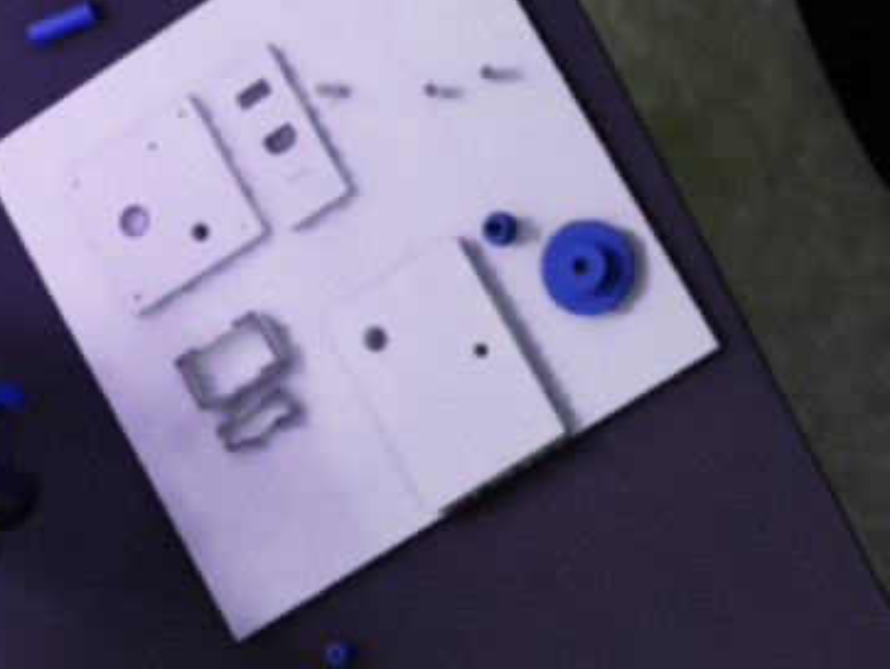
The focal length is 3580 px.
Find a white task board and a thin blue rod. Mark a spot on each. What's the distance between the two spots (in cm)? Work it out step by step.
White task board: at (200, 254), depth ≈ 240.9 cm
Thin blue rod: at (89, 15), depth ≈ 245.3 cm
Difference in the image plane ≈ 18.0 cm
Depth difference = 245.3 − 240.9 = 4.4 cm
Straight-line distance = √(difference in the image plane² + depth difference²) = √(18.0² + 4.4²) = 18.5 cm
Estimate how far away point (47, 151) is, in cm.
246.5
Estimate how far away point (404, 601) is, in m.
2.358
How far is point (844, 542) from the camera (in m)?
2.255
